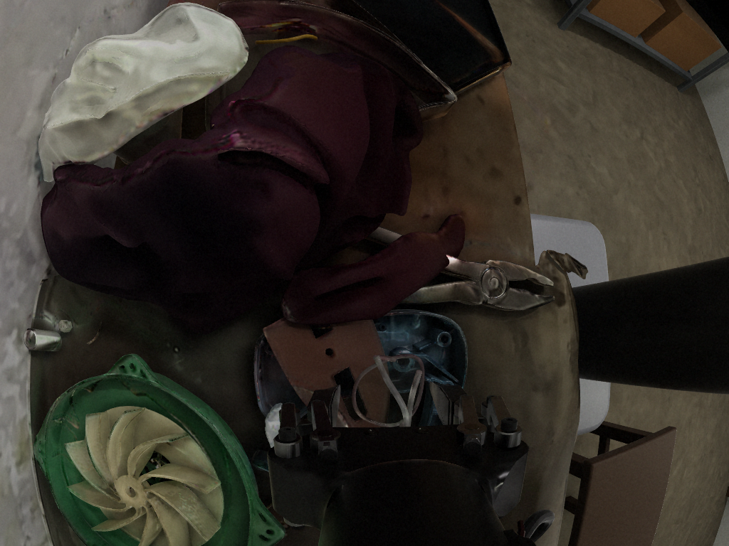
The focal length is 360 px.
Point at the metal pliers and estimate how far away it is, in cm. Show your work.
Pixel: (473, 290)
Endpoints: (476, 304), (479, 262)
Apparent span = sqrt((479 - 476)**2 + (304 - 262)**2) = 42 px
Real span ~ 3.5 cm
Distance from the camera = focal length * real span / apparent span = 360 * 3.5 / 42 = 30.0 cm
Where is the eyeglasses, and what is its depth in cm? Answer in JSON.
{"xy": [388, 379], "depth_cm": 20.6}
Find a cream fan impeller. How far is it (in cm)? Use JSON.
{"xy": [111, 434], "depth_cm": 18.4}
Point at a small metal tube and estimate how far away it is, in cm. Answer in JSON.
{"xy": [38, 343], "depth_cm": 20.0}
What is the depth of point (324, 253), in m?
0.24
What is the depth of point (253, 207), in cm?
14.2
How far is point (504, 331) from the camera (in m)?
0.30
